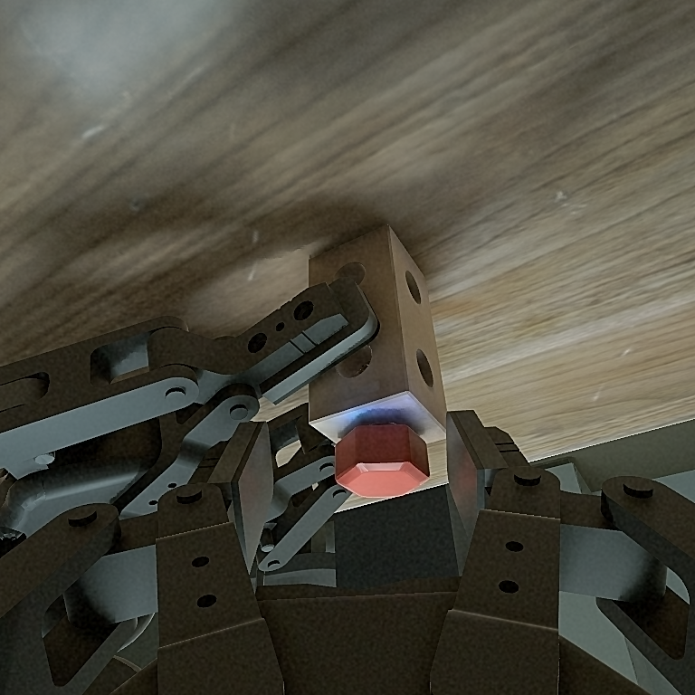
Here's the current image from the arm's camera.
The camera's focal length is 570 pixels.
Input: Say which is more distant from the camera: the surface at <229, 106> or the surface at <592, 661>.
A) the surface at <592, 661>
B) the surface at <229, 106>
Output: B
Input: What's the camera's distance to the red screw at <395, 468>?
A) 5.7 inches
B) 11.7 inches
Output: A
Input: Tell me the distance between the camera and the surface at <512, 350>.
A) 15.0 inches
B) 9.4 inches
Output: B
